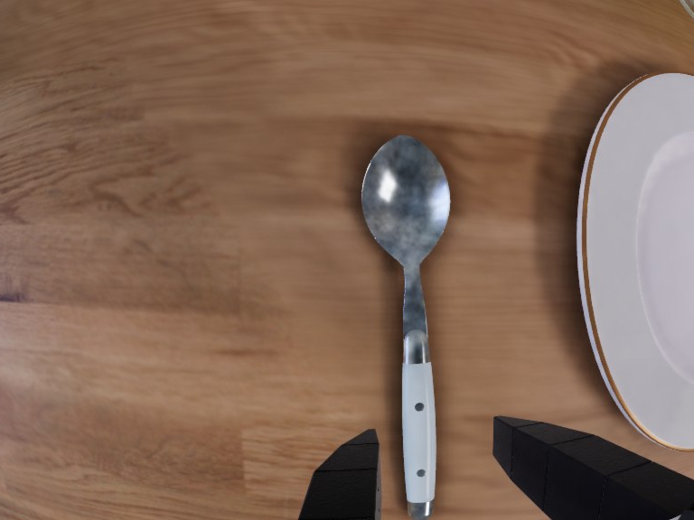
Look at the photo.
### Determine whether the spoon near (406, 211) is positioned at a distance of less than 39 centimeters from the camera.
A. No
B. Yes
B

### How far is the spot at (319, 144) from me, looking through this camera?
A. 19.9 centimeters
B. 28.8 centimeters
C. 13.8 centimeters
A

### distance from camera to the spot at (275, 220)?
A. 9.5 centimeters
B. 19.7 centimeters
B

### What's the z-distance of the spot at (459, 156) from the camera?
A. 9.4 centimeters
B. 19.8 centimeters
B

